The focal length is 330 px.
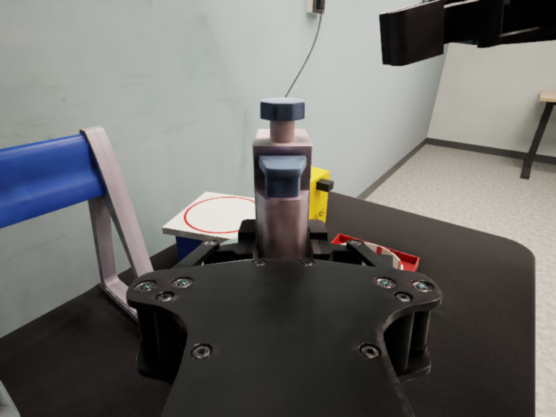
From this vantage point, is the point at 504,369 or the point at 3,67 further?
the point at 3,67

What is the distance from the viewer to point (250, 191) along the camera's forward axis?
132.3 centimetres

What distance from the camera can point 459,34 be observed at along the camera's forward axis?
0.396ft

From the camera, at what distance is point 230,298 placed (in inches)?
3.47

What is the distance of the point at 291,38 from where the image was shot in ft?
4.125

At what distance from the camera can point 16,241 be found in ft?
2.237

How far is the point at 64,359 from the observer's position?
0.415 m

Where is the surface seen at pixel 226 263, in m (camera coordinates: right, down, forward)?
(-0.017, 0.018, 0.108)

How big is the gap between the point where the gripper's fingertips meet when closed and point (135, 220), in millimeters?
292

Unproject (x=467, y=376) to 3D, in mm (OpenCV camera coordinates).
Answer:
(231, 206, 399)

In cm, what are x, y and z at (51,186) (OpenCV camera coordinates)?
(-23.2, -2.3, 33.4)

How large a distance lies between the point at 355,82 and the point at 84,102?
1.516 metres

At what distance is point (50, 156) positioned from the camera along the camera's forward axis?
0.330 m

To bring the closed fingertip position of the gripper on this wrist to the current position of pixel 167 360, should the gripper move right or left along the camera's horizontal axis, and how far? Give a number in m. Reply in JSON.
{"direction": "left", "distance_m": 0.033}

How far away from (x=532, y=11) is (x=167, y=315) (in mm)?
163

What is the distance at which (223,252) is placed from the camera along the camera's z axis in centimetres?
13.3

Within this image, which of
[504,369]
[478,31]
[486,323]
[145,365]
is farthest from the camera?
[486,323]

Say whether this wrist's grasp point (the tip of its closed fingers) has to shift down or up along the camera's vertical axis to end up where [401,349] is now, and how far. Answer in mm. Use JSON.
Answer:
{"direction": "down", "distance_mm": 24}

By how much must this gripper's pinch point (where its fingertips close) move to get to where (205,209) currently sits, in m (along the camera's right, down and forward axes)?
(-0.130, -0.013, 0.416)

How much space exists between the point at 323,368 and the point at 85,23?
0.841 metres

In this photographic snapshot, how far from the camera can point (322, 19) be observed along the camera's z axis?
140.1 centimetres

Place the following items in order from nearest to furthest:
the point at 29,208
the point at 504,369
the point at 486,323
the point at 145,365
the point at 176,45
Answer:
the point at 145,365
the point at 29,208
the point at 504,369
the point at 486,323
the point at 176,45

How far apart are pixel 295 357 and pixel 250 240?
3.13 inches

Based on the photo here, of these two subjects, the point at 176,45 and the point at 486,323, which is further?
the point at 176,45

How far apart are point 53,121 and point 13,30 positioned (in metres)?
0.167

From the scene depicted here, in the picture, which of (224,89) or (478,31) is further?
(224,89)

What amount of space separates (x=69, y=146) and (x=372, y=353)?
375 millimetres
